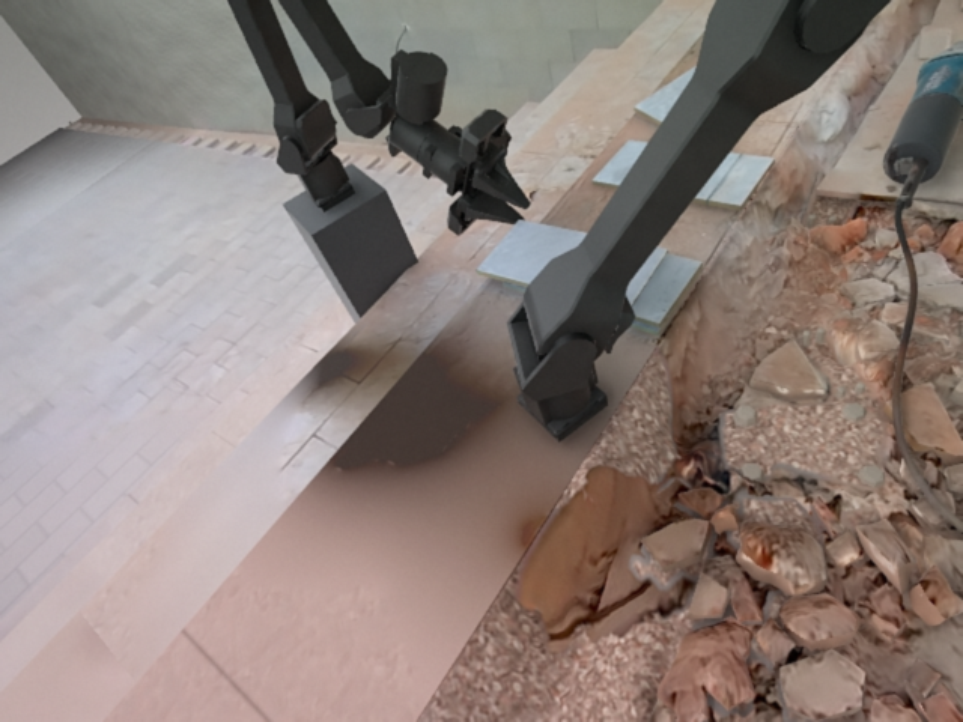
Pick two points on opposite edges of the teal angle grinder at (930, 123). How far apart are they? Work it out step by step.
Physical size ≈ 6.0 cm
Edge pixels: (904, 113), (955, 133)
Size in the image = sqrt((955 - 904)^2 + (133 - 113)^2) = 55 px
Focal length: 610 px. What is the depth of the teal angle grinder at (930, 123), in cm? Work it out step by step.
Distance from the camera = focal length * physical size / size in the image = 610 * 6.0 / 55 = 66.5 cm
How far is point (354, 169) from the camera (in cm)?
104.7
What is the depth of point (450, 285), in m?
1.01
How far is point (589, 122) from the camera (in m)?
1.23
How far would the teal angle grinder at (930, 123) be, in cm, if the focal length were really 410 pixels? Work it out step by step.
Distance from the camera = focal length * physical size / size in the image = 410 * 6.0 / 55 = 44.7 cm
